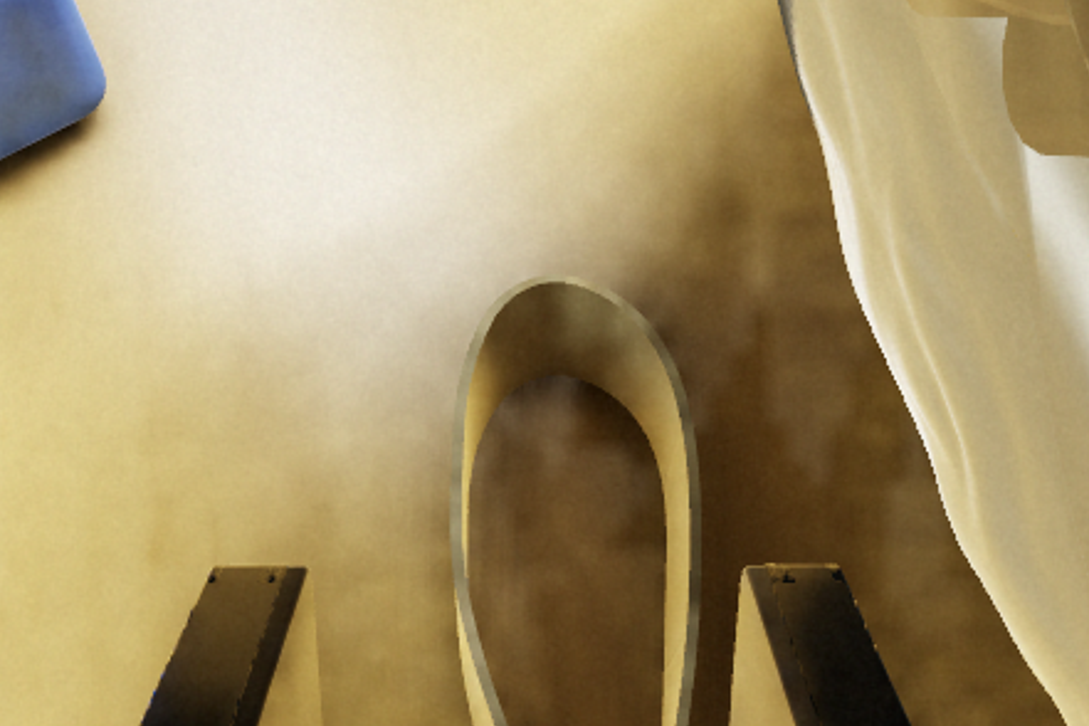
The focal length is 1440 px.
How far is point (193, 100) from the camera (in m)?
0.161
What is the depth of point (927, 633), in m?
0.143
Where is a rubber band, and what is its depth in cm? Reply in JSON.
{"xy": [603, 354], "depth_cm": 14.6}
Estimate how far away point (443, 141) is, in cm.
15.9
